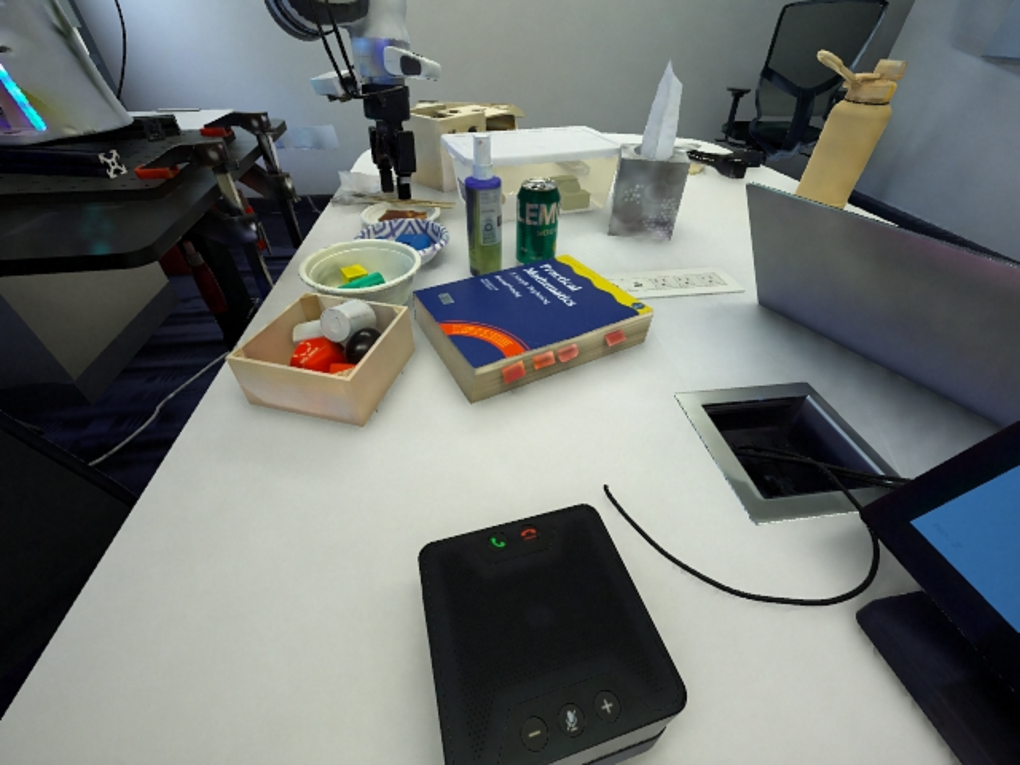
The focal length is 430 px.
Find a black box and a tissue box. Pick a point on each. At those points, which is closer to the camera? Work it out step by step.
Black box: pixel (555, 604), depth ≈ 23.6 cm
Tissue box: pixel (651, 163), depth ≈ 70.6 cm
Comparison: 23.6 < 70.6
Closer: black box
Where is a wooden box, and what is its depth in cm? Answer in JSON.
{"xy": [257, 375], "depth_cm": 41.4}
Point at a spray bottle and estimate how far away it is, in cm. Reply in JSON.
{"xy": [486, 228], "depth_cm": 60.8}
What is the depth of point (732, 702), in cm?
26.2
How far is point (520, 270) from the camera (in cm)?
59.3
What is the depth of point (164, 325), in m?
1.871
